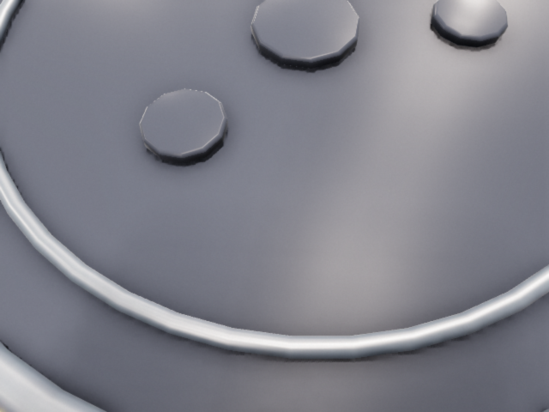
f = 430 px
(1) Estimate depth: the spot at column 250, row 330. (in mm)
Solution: The spot at column 250, row 330 sits about 24mm away.
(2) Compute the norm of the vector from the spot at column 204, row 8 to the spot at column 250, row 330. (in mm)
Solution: Around 28mm, point to point.
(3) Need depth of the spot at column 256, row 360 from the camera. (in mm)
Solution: That's 24mm.
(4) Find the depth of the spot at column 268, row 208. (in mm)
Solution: 28mm, roughly.
